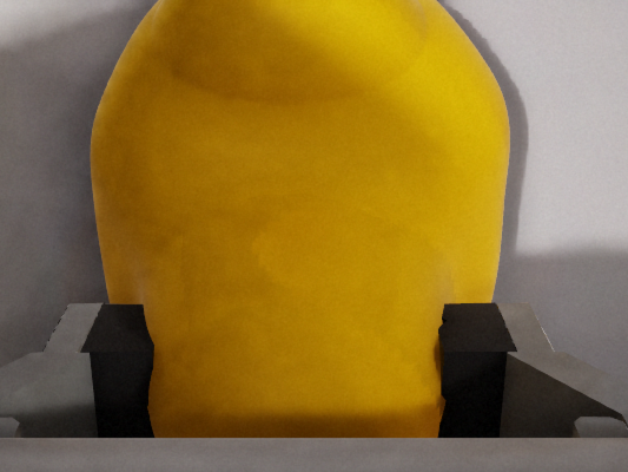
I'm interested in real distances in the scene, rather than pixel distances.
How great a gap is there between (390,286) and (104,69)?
8.0cm

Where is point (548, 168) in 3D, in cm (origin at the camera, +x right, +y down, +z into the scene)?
(4.6, -1.3, 17.8)

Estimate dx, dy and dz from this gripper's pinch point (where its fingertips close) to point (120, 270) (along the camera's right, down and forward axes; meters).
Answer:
(-0.029, -0.011, 0.005)

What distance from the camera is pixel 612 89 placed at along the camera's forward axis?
0.172 metres

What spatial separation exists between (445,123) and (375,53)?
0.055 feet

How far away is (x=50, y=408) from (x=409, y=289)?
4.8 centimetres

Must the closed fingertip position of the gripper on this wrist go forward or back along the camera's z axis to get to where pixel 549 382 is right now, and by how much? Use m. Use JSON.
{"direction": "back", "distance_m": 0.027}

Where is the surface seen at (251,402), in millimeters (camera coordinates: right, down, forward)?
(-7, 20, 108)

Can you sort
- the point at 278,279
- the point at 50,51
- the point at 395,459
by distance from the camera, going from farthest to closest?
the point at 50,51
the point at 278,279
the point at 395,459

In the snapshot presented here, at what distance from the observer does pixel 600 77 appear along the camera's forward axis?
6.74 inches

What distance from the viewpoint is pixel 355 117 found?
0.401ft

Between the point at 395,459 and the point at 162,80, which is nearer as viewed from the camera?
the point at 395,459

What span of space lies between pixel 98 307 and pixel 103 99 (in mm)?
31

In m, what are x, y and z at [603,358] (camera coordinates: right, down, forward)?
(0.062, 0.026, 0.194)

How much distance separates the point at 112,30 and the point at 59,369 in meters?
0.076

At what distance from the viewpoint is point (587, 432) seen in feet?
0.322

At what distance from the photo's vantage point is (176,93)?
12.3 cm

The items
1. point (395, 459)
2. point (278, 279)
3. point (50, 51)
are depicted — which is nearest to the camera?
point (395, 459)

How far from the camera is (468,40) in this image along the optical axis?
0.136m

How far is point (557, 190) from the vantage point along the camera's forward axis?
0.588ft

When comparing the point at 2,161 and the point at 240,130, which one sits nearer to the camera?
the point at 240,130

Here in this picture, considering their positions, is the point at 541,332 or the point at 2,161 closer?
the point at 541,332

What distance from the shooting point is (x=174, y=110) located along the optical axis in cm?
12.4

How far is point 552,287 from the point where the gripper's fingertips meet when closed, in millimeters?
71

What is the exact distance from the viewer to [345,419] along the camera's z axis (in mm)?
109

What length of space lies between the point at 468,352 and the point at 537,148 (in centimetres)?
7.1

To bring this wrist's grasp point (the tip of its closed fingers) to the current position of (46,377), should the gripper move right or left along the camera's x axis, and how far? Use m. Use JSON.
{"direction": "left", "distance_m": 0.031}
